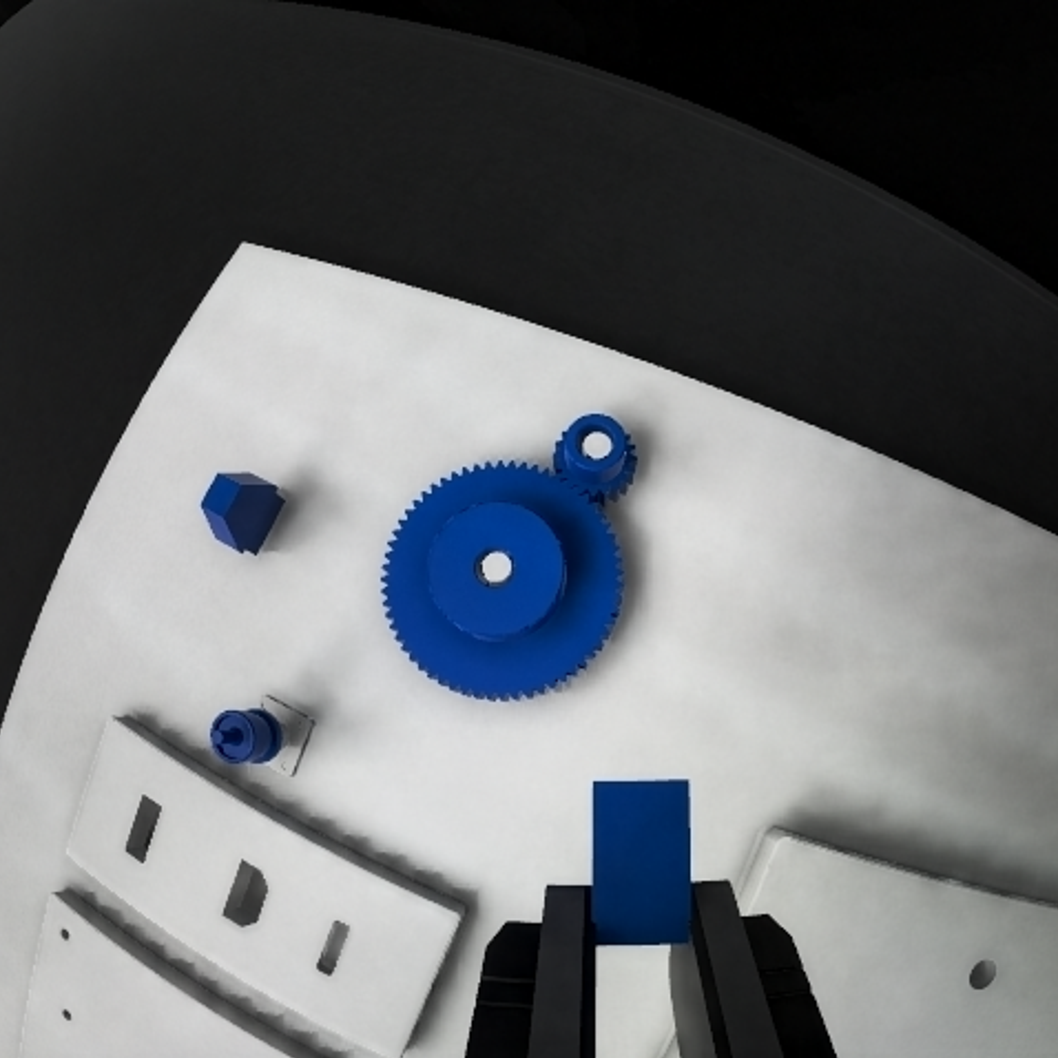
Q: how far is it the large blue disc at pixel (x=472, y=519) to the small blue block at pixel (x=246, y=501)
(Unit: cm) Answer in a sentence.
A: The direct distance between the large blue disc at pixel (x=472, y=519) and the small blue block at pixel (x=246, y=501) works out to 6.2cm.
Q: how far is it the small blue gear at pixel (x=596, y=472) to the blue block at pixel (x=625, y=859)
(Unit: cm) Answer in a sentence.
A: The direct distance between the small blue gear at pixel (x=596, y=472) and the blue block at pixel (x=625, y=859) works out to 10.8cm.
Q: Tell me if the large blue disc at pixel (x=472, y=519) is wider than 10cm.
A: no
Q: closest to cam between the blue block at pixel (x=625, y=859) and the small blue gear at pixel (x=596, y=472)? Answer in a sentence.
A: In the comparison between the blue block at pixel (x=625, y=859) and the small blue gear at pixel (x=596, y=472), the closer to the camera is the blue block.
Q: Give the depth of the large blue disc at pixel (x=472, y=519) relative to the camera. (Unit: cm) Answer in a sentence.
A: The distance between the lens and the large blue disc at pixel (x=472, y=519) is 16.5cm.
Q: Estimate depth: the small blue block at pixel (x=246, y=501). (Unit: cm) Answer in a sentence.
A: The distance from the camera to the small blue block at pixel (x=246, y=501) is 16.6cm.
